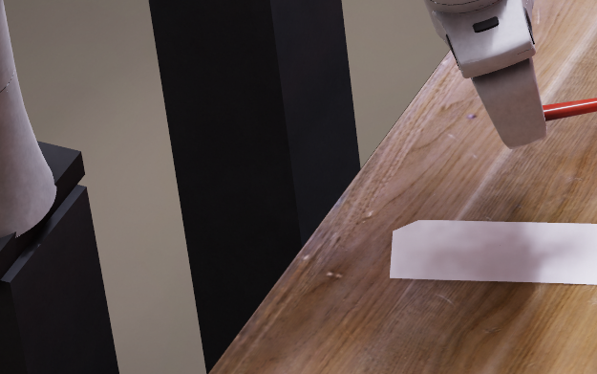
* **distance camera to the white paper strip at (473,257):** 3.17 metres
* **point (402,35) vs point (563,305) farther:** point (402,35)
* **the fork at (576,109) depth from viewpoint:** 3.12 metres
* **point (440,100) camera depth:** 3.35 metres
